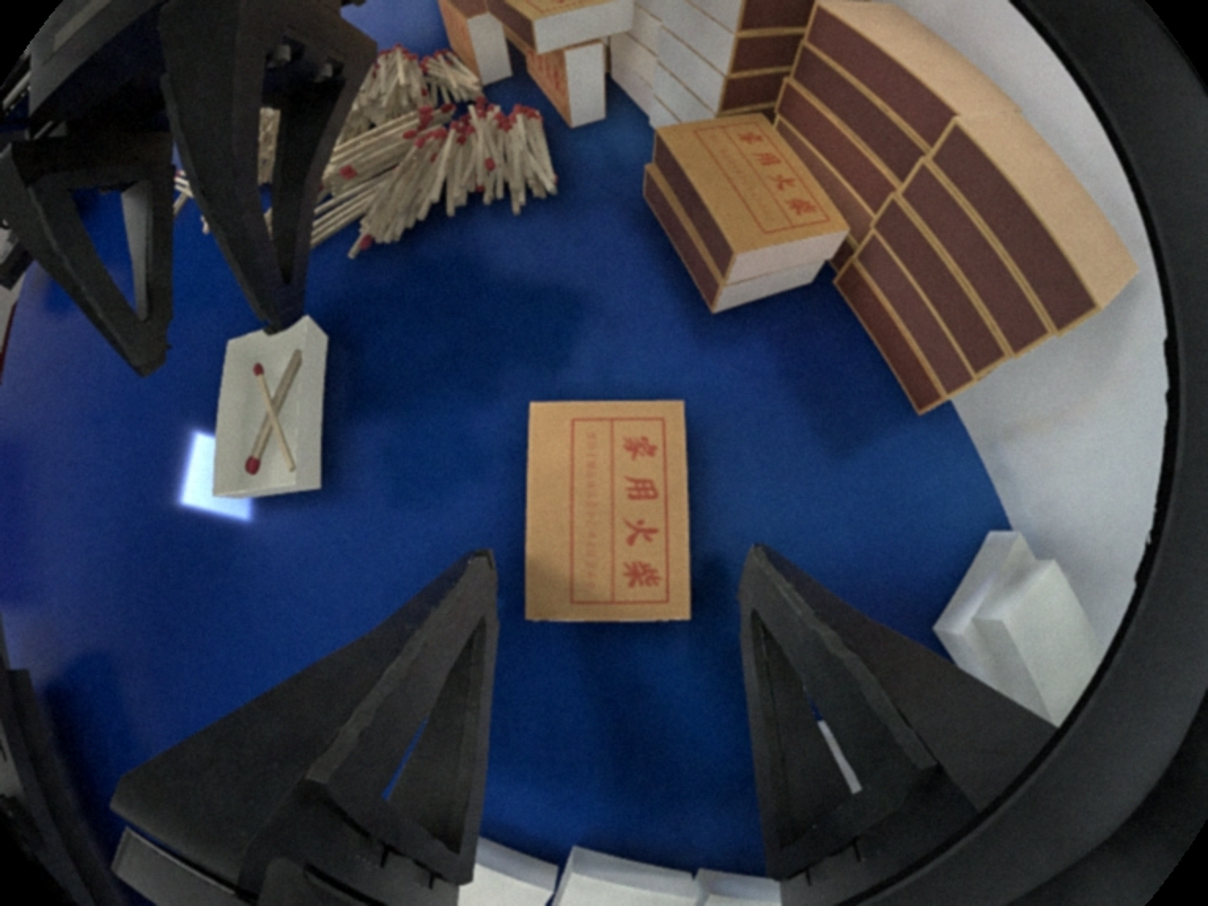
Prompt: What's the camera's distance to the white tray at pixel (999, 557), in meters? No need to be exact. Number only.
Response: 0.10

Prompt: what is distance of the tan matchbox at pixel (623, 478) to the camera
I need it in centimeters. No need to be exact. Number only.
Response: 11

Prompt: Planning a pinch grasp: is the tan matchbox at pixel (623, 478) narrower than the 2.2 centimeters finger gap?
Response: no

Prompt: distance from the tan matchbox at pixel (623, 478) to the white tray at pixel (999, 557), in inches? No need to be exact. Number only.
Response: 4

